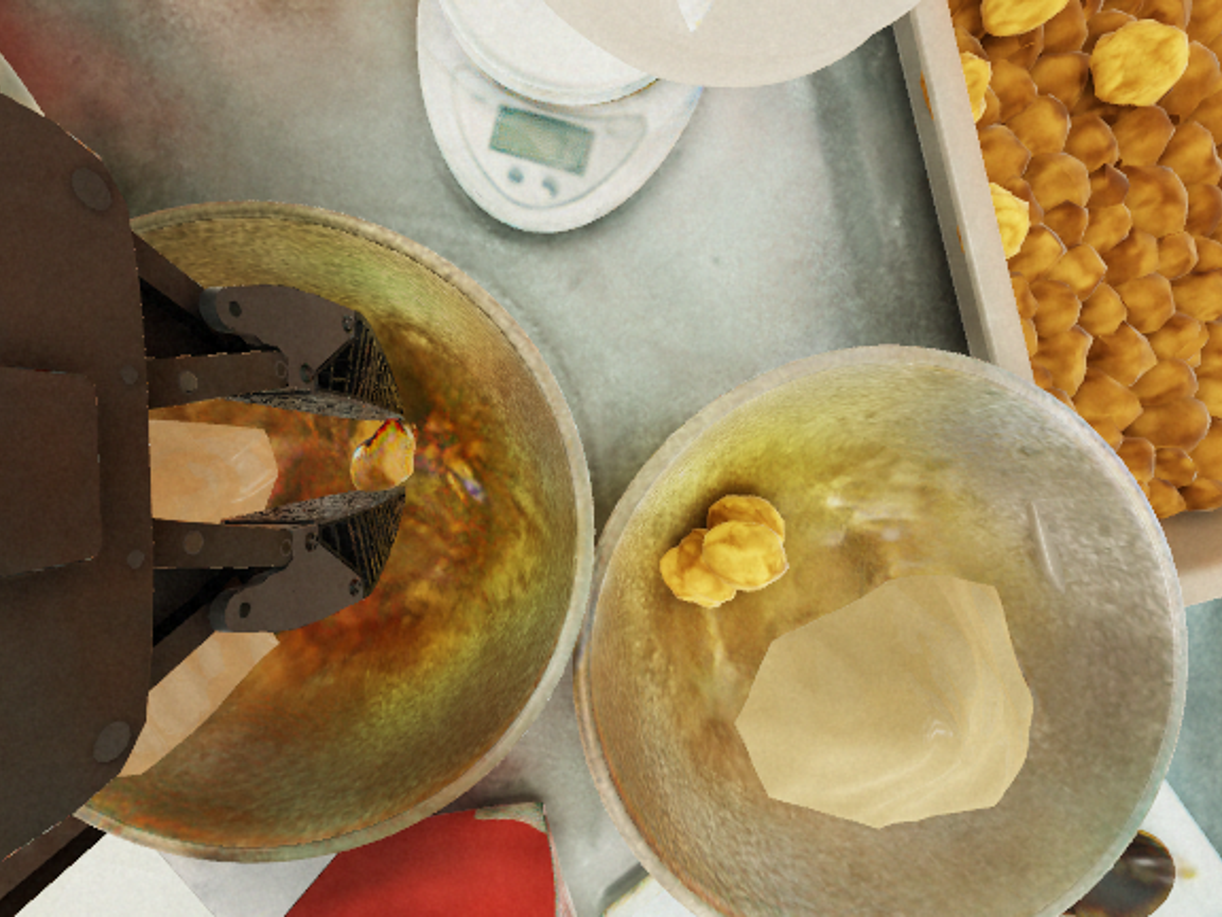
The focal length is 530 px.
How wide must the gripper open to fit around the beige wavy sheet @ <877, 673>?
100 millimeters
